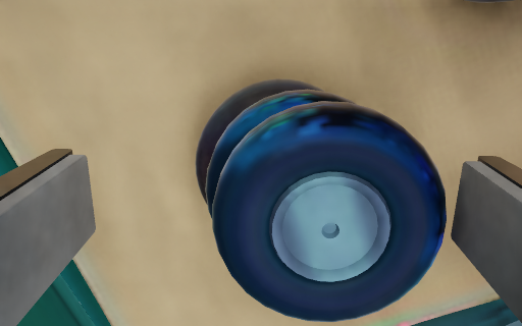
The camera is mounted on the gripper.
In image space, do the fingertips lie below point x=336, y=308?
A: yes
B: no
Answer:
B
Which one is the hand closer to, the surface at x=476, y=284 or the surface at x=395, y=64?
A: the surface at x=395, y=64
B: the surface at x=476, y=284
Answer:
A
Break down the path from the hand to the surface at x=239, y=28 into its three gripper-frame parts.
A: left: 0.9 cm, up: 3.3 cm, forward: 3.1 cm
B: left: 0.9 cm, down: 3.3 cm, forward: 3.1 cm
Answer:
A
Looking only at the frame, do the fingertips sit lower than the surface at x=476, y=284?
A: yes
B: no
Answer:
B
